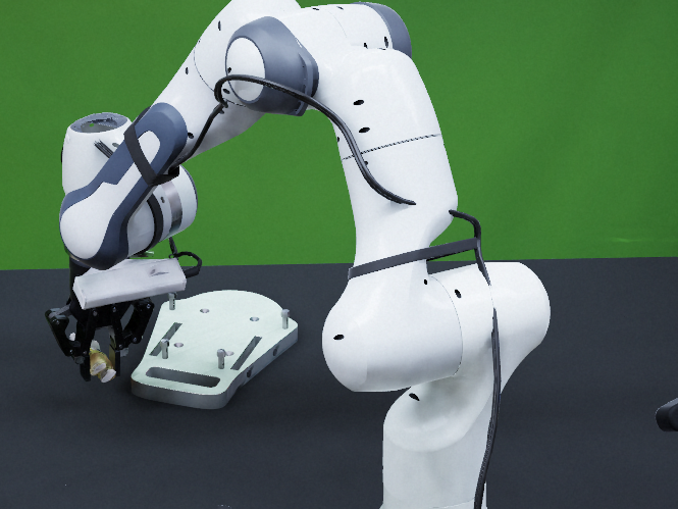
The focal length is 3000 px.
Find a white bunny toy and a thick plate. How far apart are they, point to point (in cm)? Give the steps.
White bunny toy: pixel (106, 373), depth: about 374.1 cm
Thick plate: pixel (195, 329), depth: about 393.5 cm
Offset in the image plane: about 11.7 cm
Depth offset = 393.5 - 374.1 = 19.4 cm
Straight-line distance = sqrt(offset in the image plane^2 + depth offset^2) = sqrt(11.7^2 + 19.4^2) = 22.7 cm
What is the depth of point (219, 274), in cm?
412.0
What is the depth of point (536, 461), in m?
3.686
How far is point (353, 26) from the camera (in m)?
3.233
